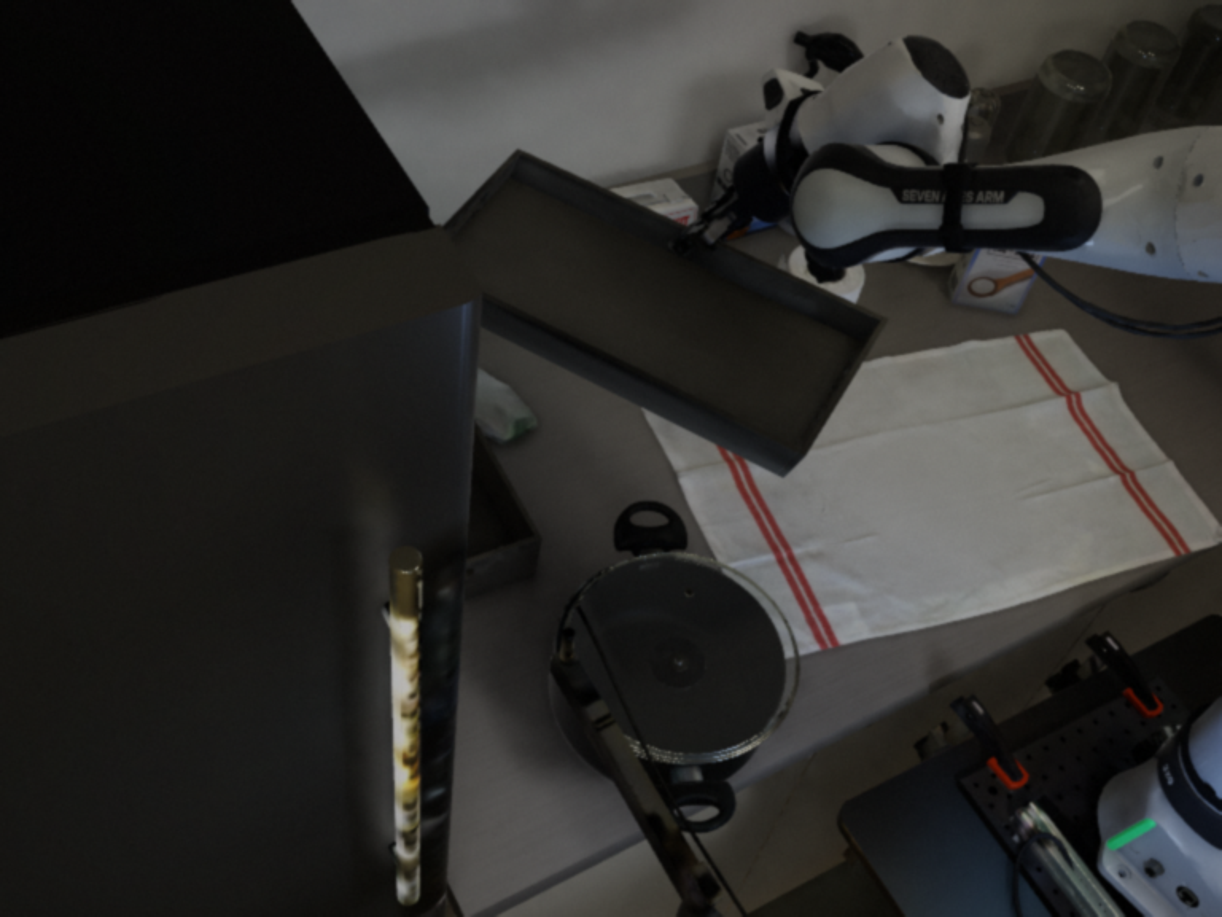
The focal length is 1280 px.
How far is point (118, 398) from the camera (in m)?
0.571
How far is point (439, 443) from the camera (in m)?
0.709
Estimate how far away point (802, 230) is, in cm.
105.2
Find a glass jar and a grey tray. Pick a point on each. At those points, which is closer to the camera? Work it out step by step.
Glass jar: at (1044, 128), depth ≈ 197.3 cm
Grey tray: at (616, 288), depth ≈ 130.9 cm
Depths: 130.9 < 197.3
Closer to the camera: grey tray
